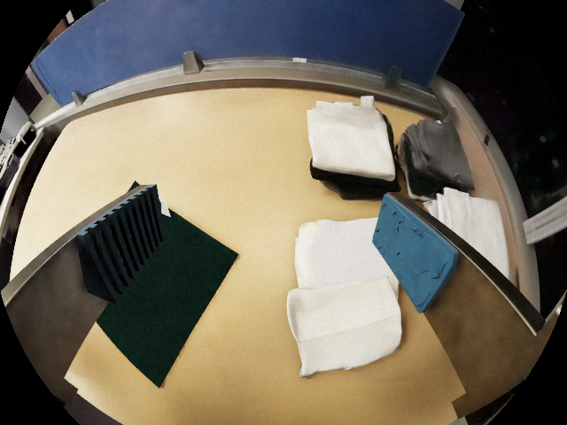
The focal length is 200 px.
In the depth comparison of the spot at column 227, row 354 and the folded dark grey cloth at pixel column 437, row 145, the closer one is the spot at column 227, row 354.
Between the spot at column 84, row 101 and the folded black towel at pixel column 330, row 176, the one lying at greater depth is the spot at column 84, row 101.
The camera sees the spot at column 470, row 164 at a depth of 372 mm.
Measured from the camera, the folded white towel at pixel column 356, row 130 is 340 mm away.
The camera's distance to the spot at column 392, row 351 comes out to 243 mm.
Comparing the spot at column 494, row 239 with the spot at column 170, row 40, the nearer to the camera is the spot at column 494, row 239.
